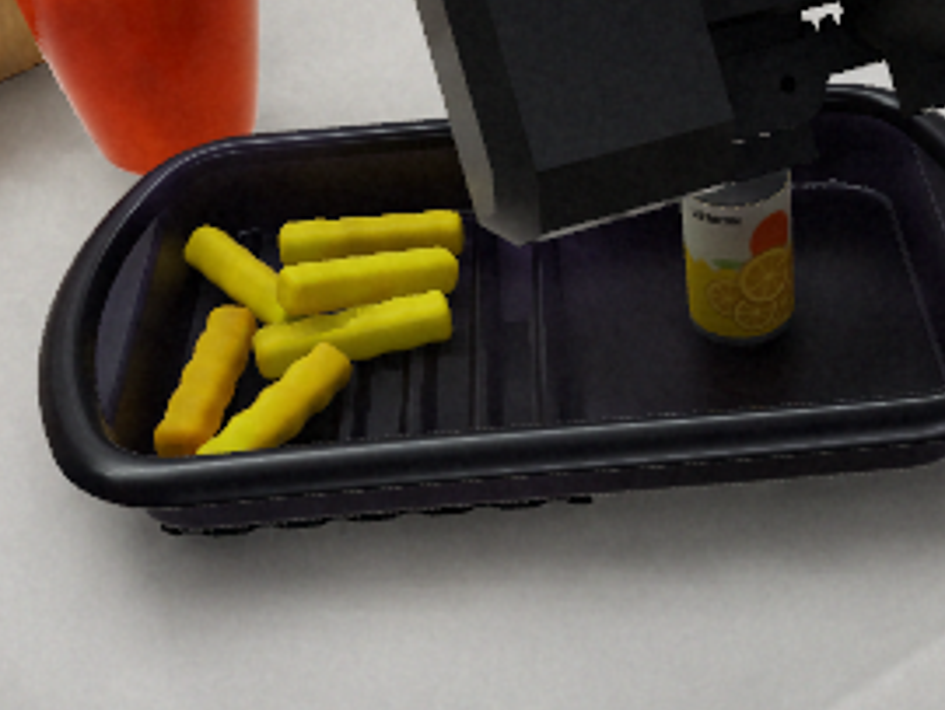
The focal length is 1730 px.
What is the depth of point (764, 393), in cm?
44.4
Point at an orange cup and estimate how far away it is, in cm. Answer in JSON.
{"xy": [152, 103], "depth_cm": 52.5}
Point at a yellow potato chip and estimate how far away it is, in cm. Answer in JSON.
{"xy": [225, 327], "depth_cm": 46.0}
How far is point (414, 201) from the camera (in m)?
0.517
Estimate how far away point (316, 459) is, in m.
0.393
